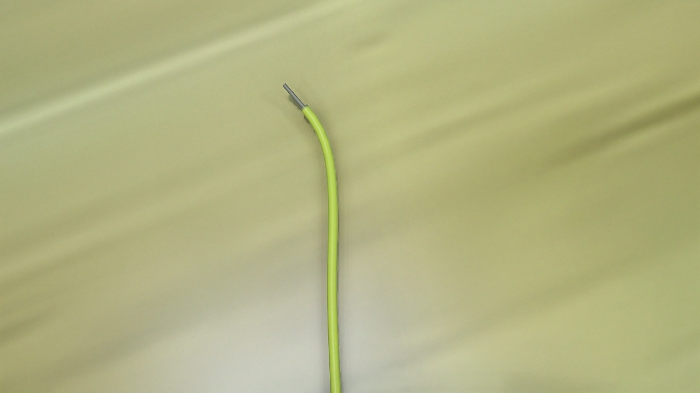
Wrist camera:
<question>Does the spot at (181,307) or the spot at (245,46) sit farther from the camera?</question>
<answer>The spot at (245,46).</answer>
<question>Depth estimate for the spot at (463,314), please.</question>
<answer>140 mm.</answer>
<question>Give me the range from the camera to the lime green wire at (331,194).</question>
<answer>146 mm.</answer>
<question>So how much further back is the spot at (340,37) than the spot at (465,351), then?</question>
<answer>26 mm.</answer>
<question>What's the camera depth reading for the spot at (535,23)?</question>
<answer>163 mm.</answer>
